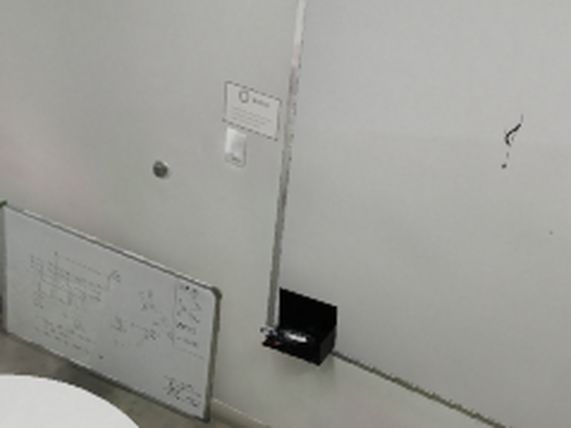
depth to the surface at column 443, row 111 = 3.02 meters.
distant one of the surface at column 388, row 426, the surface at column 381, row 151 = The surface at column 388, row 426.
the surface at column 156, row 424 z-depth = 4.06 meters.
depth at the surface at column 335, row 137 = 3.23 meters.
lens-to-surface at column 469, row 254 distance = 3.21 meters.
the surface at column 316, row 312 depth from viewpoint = 3.59 meters.
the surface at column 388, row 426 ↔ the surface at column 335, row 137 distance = 1.01 meters.
